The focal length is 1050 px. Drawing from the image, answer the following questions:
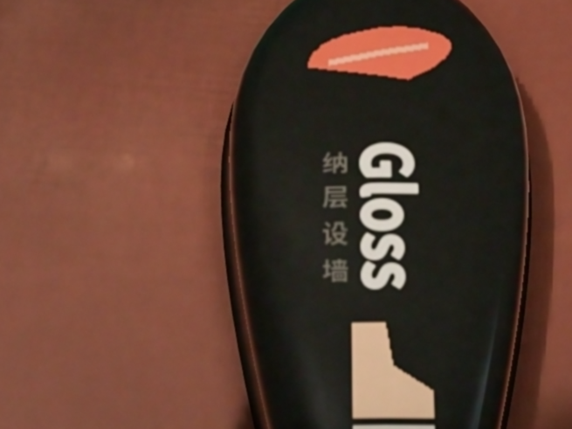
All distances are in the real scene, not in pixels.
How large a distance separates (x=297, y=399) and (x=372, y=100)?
0.051m

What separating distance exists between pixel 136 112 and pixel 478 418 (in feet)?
0.316

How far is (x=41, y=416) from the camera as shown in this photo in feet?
0.643

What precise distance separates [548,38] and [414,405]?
94mm

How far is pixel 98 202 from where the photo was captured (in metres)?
0.209

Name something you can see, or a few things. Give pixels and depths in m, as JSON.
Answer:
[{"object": "black shoe shine sponge", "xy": [411, 299], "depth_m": 0.164}]

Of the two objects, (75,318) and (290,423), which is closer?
(290,423)

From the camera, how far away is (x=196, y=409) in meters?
0.195

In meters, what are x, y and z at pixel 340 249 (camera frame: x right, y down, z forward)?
(0.009, 0.006, 0.167)

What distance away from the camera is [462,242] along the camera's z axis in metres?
0.167

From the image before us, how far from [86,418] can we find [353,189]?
0.222 feet

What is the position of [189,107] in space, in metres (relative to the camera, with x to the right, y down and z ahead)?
(-0.020, -0.022, 0.215)

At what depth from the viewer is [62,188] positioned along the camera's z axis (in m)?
0.210

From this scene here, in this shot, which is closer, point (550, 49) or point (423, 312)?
point (423, 312)

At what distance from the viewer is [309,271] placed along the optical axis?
0.167 metres

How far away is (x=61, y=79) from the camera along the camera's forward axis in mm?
218

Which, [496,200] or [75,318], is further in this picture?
[75,318]

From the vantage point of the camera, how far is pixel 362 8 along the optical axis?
0.593 feet
